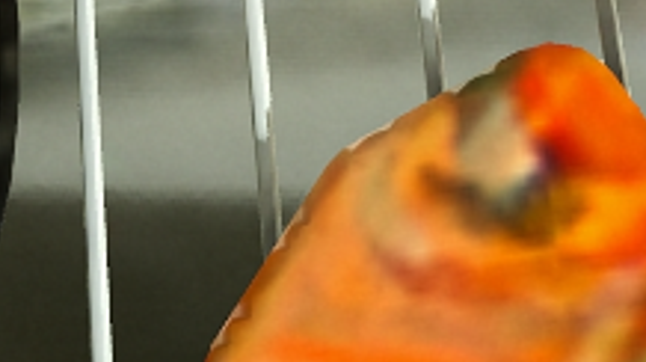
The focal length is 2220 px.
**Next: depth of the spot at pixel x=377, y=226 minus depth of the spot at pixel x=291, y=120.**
Approximately -0.433 m.

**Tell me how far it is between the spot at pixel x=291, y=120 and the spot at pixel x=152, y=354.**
Approximately 0.224 m.

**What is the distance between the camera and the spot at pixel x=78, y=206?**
Approximately 0.776 m.

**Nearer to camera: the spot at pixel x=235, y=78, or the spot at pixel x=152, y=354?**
The spot at pixel x=235, y=78.

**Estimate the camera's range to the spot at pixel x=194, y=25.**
Approximately 0.662 m.

